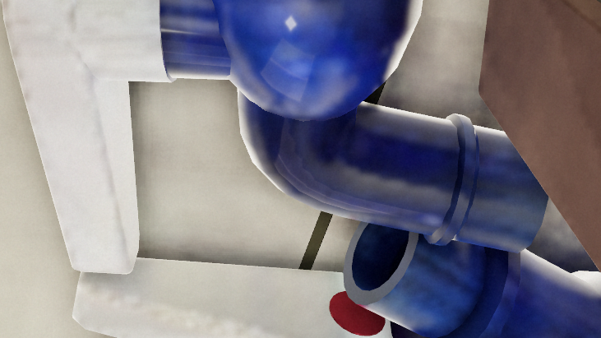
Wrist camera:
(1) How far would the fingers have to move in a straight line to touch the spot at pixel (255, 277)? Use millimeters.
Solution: 59mm
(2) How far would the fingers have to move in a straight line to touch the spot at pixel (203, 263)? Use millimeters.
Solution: 58mm
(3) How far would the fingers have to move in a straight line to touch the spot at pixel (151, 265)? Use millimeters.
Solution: 56mm
